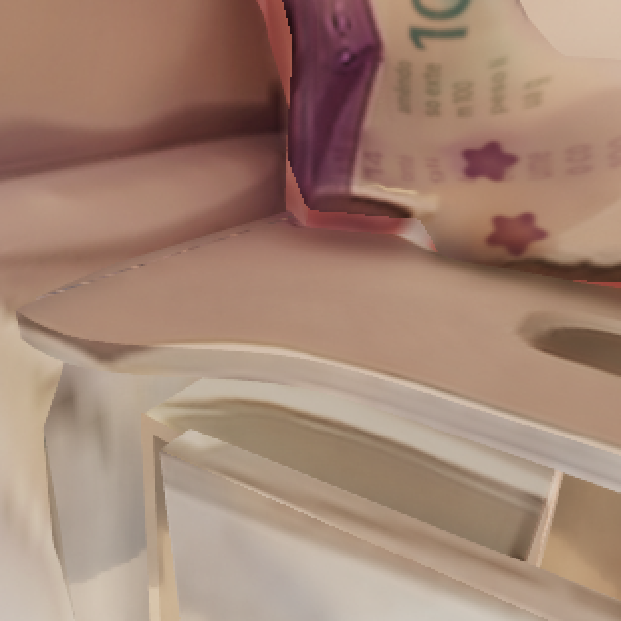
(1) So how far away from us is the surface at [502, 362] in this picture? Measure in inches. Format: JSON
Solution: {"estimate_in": 3.5}
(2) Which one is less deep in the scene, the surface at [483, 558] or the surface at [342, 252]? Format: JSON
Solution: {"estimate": "surface at [483, 558]"}
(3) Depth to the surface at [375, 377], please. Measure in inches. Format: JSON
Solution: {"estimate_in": 3.3}
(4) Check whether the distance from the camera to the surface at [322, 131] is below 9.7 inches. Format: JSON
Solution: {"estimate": true}
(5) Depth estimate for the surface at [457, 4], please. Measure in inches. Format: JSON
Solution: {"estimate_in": 5.2}
